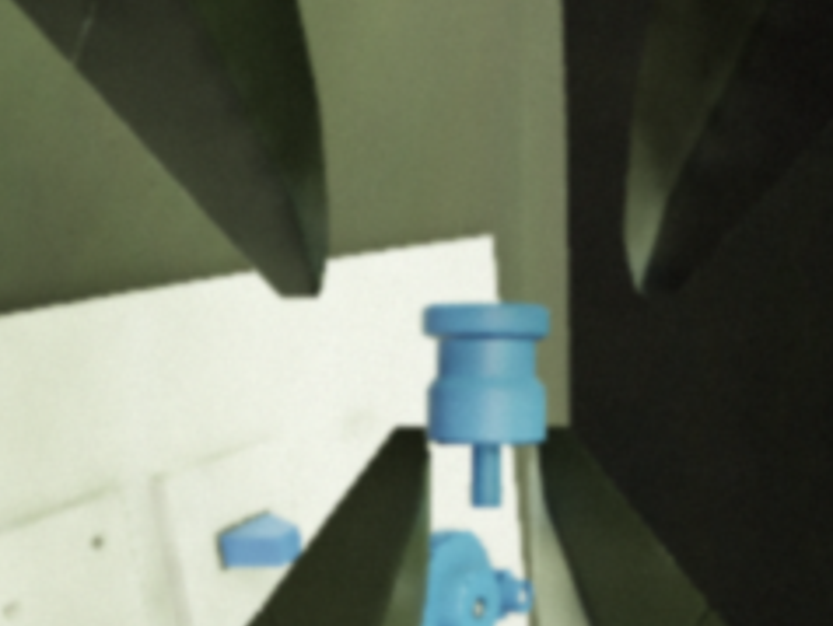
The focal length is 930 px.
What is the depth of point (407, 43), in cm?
36.7
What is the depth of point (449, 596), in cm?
35.2
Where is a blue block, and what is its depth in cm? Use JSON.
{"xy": [260, 536], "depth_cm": 25.2}
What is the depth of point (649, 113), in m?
0.08
